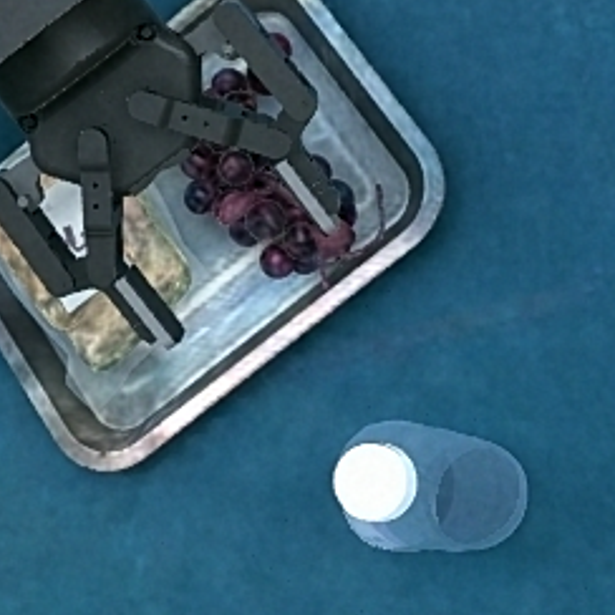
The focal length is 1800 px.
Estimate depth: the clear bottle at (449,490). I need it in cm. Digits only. 76.0
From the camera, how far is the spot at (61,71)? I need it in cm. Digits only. 71.4
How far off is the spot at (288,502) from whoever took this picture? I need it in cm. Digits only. 94.3
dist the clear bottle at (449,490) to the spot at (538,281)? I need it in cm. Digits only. 18.7
